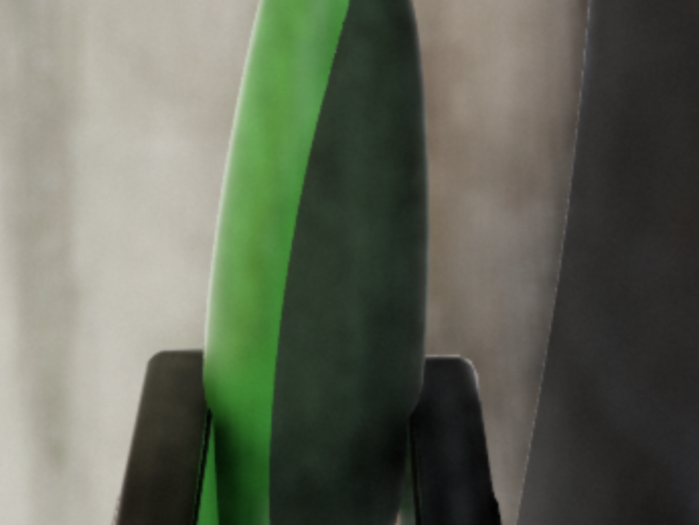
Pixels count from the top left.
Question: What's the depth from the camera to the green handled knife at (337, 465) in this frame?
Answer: It's roughly 135 mm from the lens.

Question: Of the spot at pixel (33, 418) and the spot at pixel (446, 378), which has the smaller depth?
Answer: The closer one is the spot at pixel (446, 378).

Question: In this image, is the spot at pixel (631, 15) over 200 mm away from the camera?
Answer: no

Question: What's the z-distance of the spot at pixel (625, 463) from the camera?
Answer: Around 145 mm.

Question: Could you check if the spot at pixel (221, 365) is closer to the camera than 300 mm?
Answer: yes

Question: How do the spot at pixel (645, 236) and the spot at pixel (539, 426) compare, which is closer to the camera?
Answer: It looks like the spot at pixel (645, 236) is nearer.

